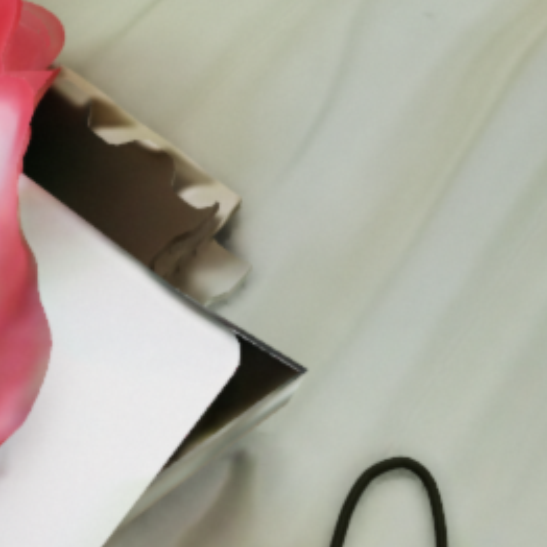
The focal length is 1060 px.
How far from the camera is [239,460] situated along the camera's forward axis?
512 mm

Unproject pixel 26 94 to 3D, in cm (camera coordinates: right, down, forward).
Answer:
(-9.1, -6.6, 39.7)

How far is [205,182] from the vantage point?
562 millimetres

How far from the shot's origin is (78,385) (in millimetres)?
439

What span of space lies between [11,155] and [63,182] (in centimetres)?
14.8

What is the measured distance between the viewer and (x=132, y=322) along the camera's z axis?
45.1cm

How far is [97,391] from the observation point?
0.438m

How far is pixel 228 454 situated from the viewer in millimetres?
513

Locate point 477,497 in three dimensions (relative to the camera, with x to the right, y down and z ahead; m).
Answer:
(0.098, 0.107, 0.514)

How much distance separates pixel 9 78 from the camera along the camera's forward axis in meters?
0.398

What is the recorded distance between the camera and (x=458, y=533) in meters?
0.505

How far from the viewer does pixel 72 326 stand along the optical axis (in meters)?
0.449

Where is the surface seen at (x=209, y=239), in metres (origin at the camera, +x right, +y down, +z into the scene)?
(-0.033, -0.018, 0.555)
